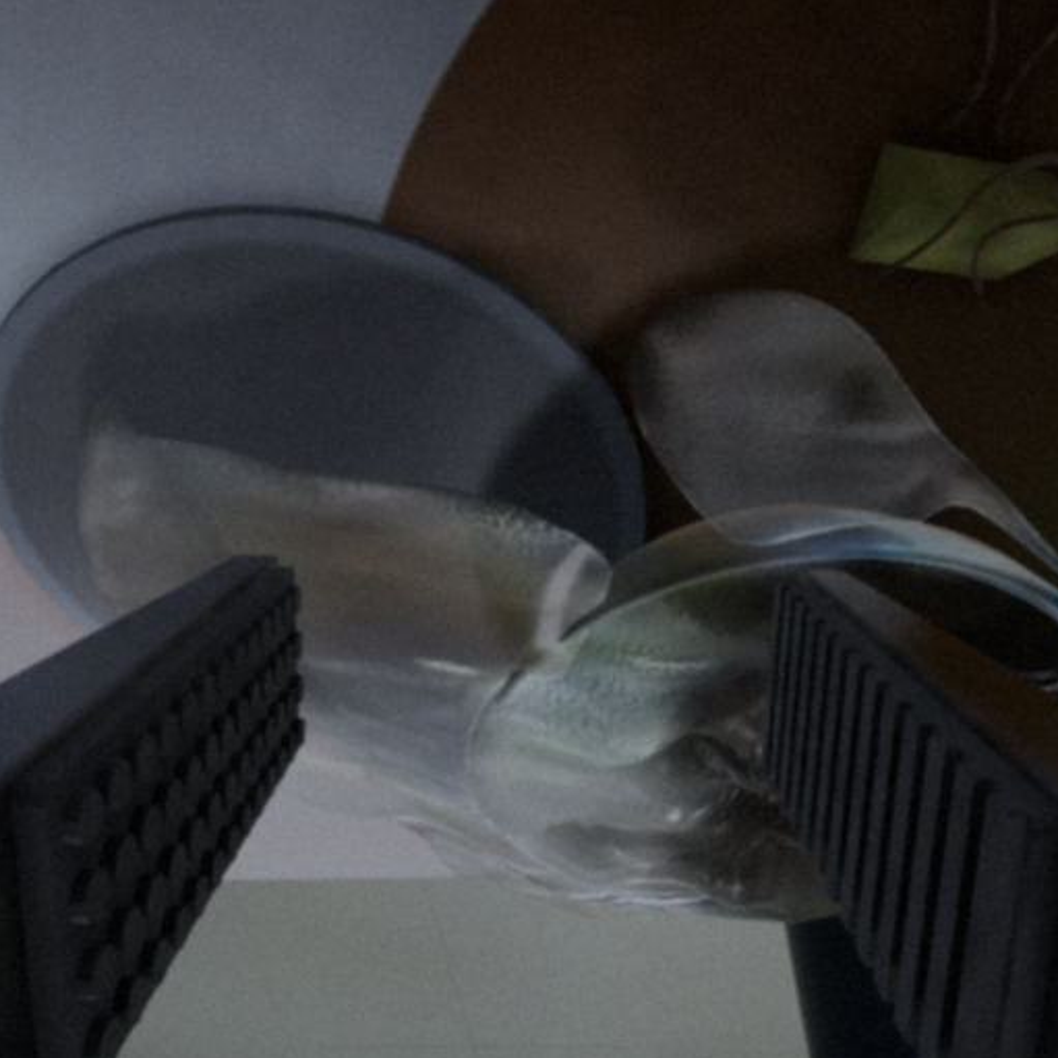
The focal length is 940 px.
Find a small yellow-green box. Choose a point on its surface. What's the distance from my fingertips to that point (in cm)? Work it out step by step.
Where the fingertips would meet: at (534, 662), depth ~ 10.7 cm
Small yellow-green box: at (903, 212), depth ~ 19.2 cm
Forward = object depth - fingertip depth = 19.2 - 10.7 = 8.5 cm
Right of the fingertips ~ 7.7 cm
Down from the fingertips ~ -8.2 cm
Straight-line distance = sqrt(forward**2 + right**2 + down**2) = sqrt(8.5**2 + 7.7**2 + (-8.2)**2) = 14.1 cm
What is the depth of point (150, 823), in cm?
6.4
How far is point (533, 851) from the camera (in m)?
0.288
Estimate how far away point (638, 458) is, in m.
0.257
